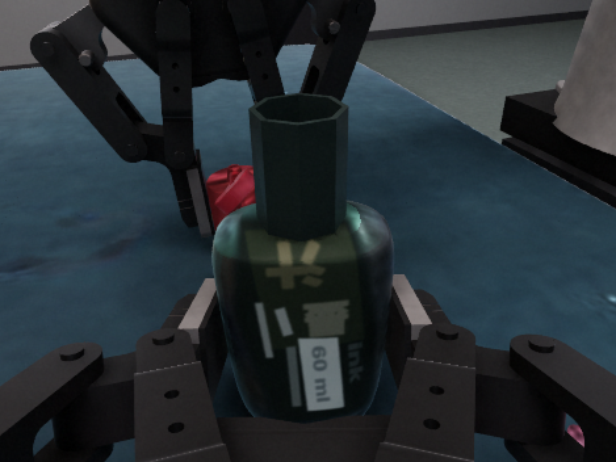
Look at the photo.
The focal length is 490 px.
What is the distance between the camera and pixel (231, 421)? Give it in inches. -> 3.5 inches.
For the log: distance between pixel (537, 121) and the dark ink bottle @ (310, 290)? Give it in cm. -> 28.5 centimeters.
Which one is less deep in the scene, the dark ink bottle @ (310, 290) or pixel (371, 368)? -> The dark ink bottle @ (310, 290).
